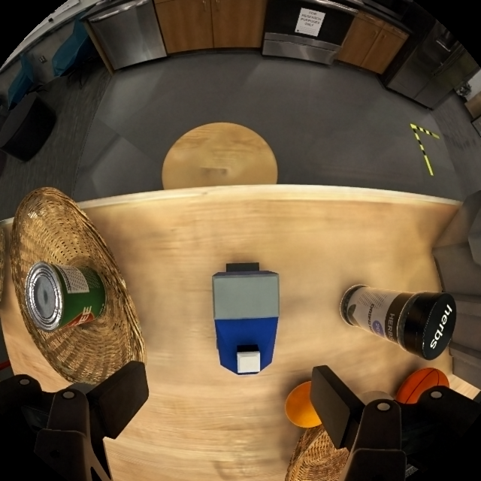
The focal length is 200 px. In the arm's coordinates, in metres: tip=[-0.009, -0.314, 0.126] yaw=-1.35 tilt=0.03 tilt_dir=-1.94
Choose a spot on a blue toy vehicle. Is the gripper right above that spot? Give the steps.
Blue toy vehicle: at (243, 322)
Spot straight below the gripper: (230, 339)
Offset right in the picture ~ 0.011 m
Offset up in the picture ~ 0.015 m
Picture right, in the arm's axes = (cos(yaw), sin(yaw)) = (cos(-1.35), sin(-1.35)) = (0.219, -0.976)
Picture up, in the arm's axes = (-sin(yaw), cos(yaw)) = (0.976, 0.219)
Move = offset right * picture right + offset up * picture up = 0.011 * (0.219, -0.976) + 0.015 * (0.976, 0.219) = (0.017, -0.007) m
New position = tip + move = (-0.009, -0.314) + (0.017, -0.007) = (0.008, -0.321) m
Length of the move = sqrt(0.017**2 + (-0.007)**2) = 0.018 m
Lined up (within 0.02 m)? 0.018 < 0.02, so yes
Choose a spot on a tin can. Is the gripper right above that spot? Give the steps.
Tin can: at (59, 285)
Spot straight below the gripper: (230, 339)
Offset right in the picture ~ -0.146 m
Offset up in the picture ~ 0.035 m
Picture right, in the arm's axes = (cos(yaw), sin(yaw)) = (cos(-1.35), sin(-1.35)) = (0.219, -0.976)
Picture up, in the arm's axes = (-sin(yaw), cos(yaw)) = (0.976, 0.219)
Move = offset right * picture right + offset up * picture up = -0.146 * (0.219, -0.976) + 0.035 * (0.976, 0.219) = (0.002, 0.150) m
New position = tip + move = (-0.009, -0.314) + (0.002, 0.150) = (-0.007, -0.164) m
Length of the move = sqrt(0.002**2 + 0.150**2) = 0.150 m
Lined up (within 0.02 m)? 0.150 >= 0.02, so no
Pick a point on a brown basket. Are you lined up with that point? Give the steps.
Brown basket: at (102, 324)
Spot straight below the gripper: (230, 339)
Offset right in the picture ~ -0.156 m
Offset up in the picture ~ -0.018 m, after correcting for the viewing angle (in raw pixels, the point is above the landing spot)
Picture right, in the arm's axes = (cos(yaw), sin(yaw)) = (cos(-1.35), sin(-1.35)) = (0.219, -0.976)
Picture up, in the arm's axes = (-sin(yaw), cos(yaw)) = (0.976, 0.219)
Move = offset right * picture right + offset up * picture up = -0.156 * (0.219, -0.976) + (-0.018) * (0.976, 0.219) = (-0.052, 0.148) m
New position = tip + move = (-0.009, -0.314) + (-0.052, 0.148) = (-0.061, -0.166) m
Length of the move = sqrt((-0.052)**2 + 0.148**2) = 0.157 m
Lined up (within 0.02 m)? 0.157 >= 0.02, so no
